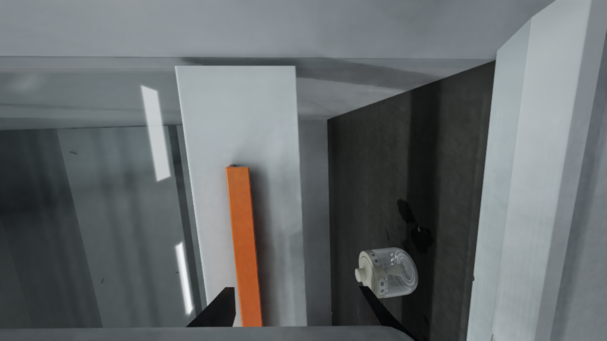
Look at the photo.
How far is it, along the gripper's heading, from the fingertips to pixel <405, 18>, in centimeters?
About 6.9 centimeters along the axis.
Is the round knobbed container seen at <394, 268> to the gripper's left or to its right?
Right, no doubt.
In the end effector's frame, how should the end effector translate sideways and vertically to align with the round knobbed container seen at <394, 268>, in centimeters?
The gripper should go 15.9 centimeters to the right and 12.0 centimeters down.
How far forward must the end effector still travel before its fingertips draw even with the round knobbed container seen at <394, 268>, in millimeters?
Approximately 201 millimeters.
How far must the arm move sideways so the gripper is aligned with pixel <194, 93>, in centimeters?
About 9.0 centimeters to the left.
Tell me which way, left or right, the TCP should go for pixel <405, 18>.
I'd say right.
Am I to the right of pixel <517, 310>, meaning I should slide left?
No
